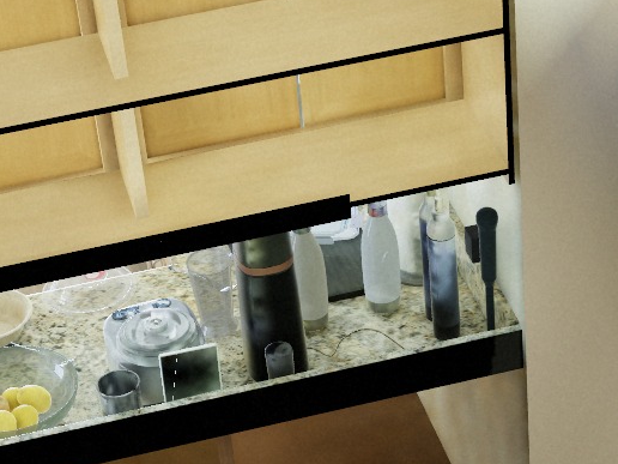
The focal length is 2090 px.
Let me know the depth of the blue cylinder at [443, 233]. [meters]
~4.43 metres
Less than 2 metres from the camera: is that where the steel cup at [116, 389] is? Reply YES or NO.
NO
What's the depth of pixel [248, 118] in this frame in meters?
~4.37 metres
Distance between the steel cup at [116, 389] and the clear plastic container at [217, 269] please
[meters]
~0.42 metres
Tell me how far into the scene the clear plastic container at [217, 269] sits, measured from the camera. [meters]
~4.68 metres
